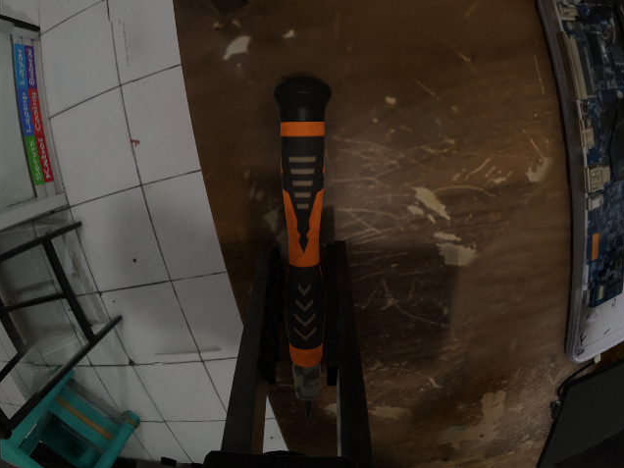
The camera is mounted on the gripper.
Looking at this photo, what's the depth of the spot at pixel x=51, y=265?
It's about 81.5 centimetres away.

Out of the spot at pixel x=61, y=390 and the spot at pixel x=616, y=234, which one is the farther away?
My answer is the spot at pixel x=61, y=390.

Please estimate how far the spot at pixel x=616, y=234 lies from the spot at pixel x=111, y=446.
It comes to 149.4 centimetres.

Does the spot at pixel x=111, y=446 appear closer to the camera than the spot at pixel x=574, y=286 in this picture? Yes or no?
no

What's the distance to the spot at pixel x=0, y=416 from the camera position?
Somewhere near 51.9 centimetres.

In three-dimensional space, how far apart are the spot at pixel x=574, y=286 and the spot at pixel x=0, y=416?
approx 105.7 centimetres

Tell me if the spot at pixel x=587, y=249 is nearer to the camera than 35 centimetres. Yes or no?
yes

